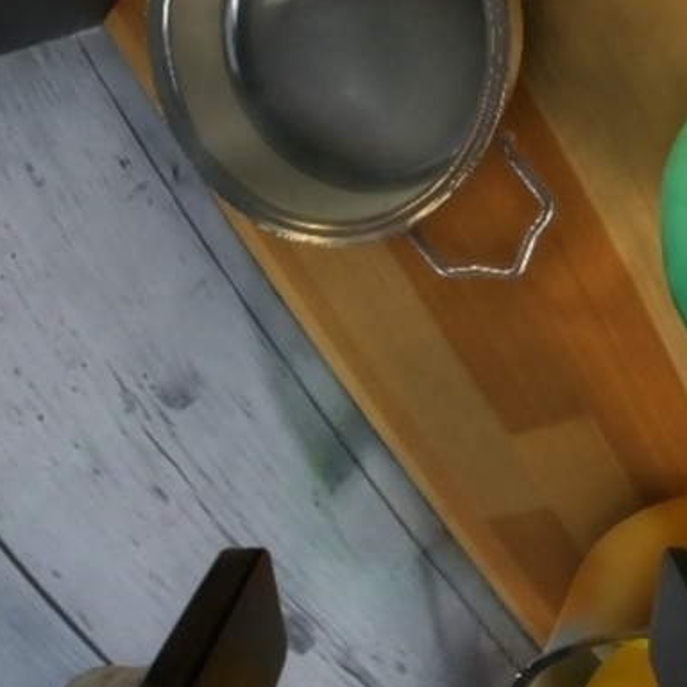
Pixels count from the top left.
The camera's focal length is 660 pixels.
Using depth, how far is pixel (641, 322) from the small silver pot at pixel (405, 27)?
0.097 m
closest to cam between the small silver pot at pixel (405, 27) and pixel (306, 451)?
the small silver pot at pixel (405, 27)
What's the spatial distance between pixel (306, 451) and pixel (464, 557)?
0.081 m
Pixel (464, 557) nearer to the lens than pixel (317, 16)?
nope
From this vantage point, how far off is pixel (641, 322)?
0.158 m
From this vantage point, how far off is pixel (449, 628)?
0.225 m
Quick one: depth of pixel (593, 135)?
0.142 m
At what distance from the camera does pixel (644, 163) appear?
0.138 m
